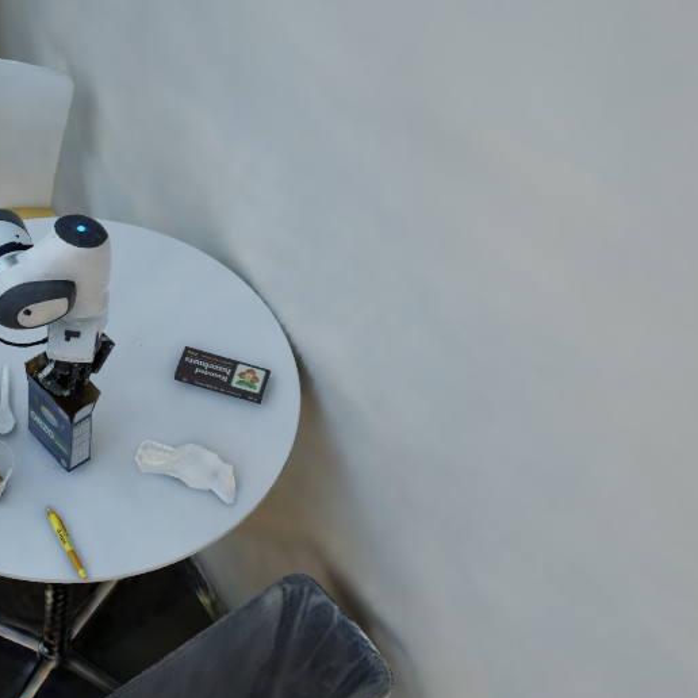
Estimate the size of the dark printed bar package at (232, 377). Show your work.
Actual size ≈ 15.5 cm
Endpoints: (178, 362), (266, 387)
Apparent size = √((266 − 178)² + (387 − 362)²) = 91 px
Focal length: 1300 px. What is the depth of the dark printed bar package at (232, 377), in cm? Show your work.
Distance = focal length × actual size / apparent size = 1300 × 15.5 / 91 = 221.4 cm
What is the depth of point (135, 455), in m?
2.108
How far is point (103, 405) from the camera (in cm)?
216.1
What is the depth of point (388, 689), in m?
2.247
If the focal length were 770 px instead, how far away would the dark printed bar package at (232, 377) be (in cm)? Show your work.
Distance = focal length × actual size / apparent size = 770 × 15.5 / 91 = 131.2 cm
